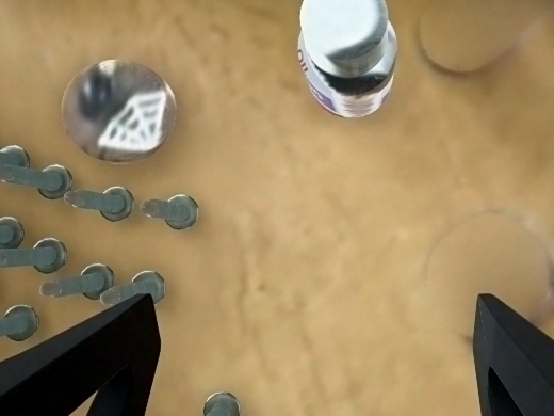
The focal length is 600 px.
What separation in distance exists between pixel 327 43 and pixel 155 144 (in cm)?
9.6

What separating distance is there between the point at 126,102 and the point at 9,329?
9.3 cm

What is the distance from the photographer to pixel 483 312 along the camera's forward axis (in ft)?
0.358

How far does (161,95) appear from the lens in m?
0.240

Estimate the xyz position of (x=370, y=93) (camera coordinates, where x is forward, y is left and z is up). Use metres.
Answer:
(0.203, -0.033, 0.040)

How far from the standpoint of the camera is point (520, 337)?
0.292 feet

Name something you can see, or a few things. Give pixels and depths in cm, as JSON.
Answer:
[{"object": "screw", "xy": [47, 256], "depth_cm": 24.3}]

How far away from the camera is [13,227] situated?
25.2 cm

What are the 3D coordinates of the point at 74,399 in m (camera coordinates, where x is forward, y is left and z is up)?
(0.096, 0.029, -0.028)

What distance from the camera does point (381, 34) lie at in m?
0.170

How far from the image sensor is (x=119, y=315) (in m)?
0.110

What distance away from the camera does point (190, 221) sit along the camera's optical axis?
24.1 centimetres

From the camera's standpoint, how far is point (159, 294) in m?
0.242
